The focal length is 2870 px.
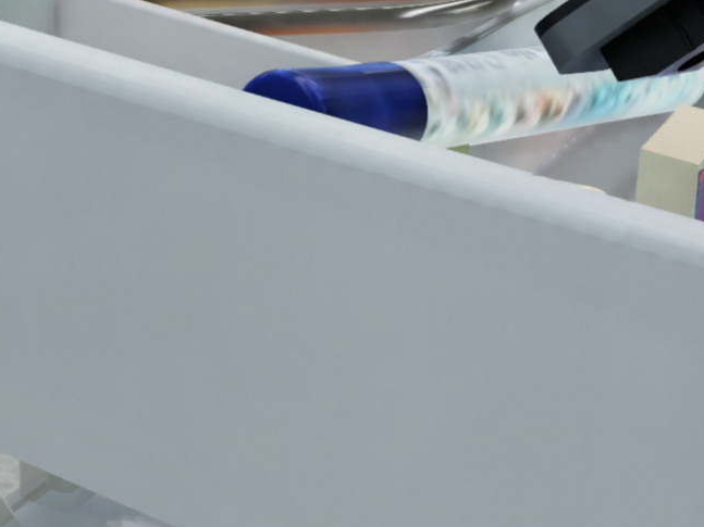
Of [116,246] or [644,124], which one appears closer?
[116,246]

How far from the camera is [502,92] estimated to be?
419 millimetres

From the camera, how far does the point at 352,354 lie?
0.37 m

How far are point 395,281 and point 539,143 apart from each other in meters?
0.12

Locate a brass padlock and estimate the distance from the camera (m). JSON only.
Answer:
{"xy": [468, 8], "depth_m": 0.433}

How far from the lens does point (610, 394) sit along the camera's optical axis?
34.8 centimetres

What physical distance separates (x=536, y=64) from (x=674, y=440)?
102 mm

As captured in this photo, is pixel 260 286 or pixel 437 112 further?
pixel 437 112

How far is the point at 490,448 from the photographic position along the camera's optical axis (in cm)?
36.0

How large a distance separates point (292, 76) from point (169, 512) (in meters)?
0.06

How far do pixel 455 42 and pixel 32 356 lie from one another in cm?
8.6

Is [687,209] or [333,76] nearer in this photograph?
[333,76]

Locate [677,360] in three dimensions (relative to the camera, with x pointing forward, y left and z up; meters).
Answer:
(0.341, -0.039, -0.012)

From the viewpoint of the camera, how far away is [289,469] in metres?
0.38

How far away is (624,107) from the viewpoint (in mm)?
462

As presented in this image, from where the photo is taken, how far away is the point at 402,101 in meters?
0.39

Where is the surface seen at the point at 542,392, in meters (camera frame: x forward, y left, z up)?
(0.353, -0.023, -0.016)

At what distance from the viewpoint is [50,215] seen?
0.38 metres
